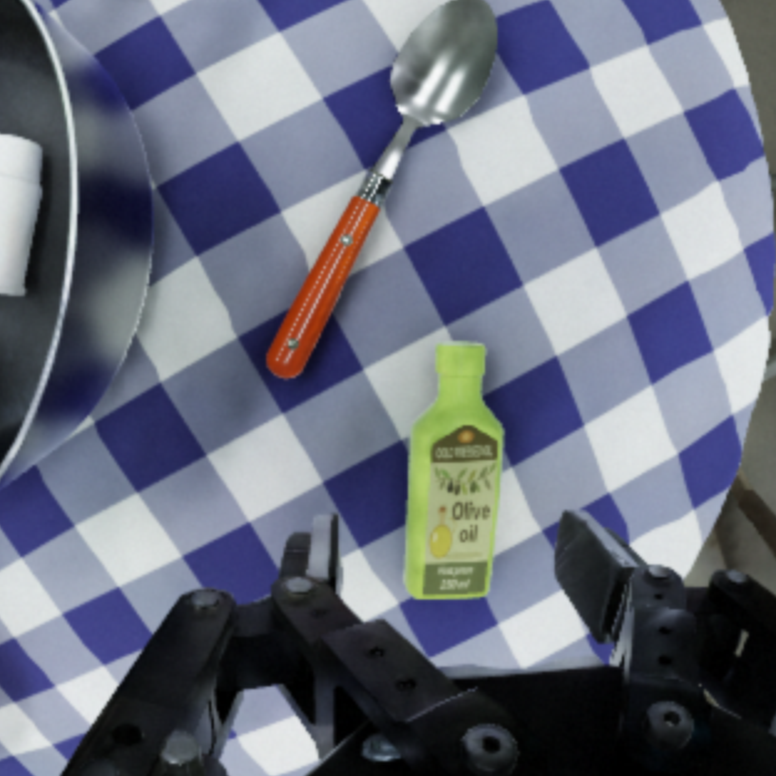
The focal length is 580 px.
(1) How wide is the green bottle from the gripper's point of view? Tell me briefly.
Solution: It measures about 42 mm.
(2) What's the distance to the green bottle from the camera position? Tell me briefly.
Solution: Roughly 251 mm.
